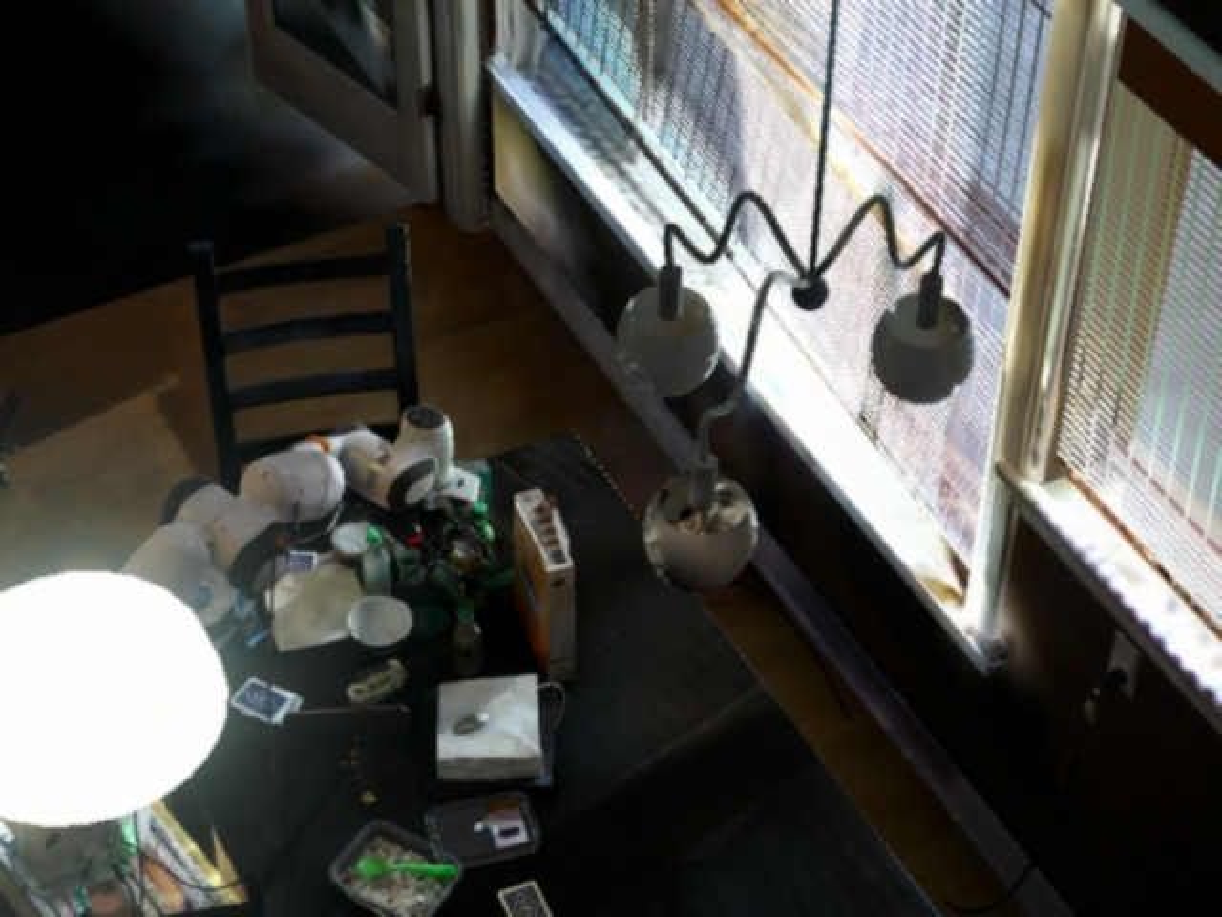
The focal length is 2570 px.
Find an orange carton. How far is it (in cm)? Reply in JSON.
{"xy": [533, 583], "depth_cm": 436.5}
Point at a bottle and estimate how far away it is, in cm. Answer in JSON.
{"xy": [464, 633], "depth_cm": 437.8}
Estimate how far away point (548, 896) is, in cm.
412.6
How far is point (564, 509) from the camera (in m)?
4.746
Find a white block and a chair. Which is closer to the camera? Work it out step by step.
White block: at (518, 755), depth ≈ 422.1 cm
Chair: at (333, 323), depth ≈ 496.8 cm
Depths: 422.1 < 496.8
Closer: white block
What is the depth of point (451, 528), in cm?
465.9
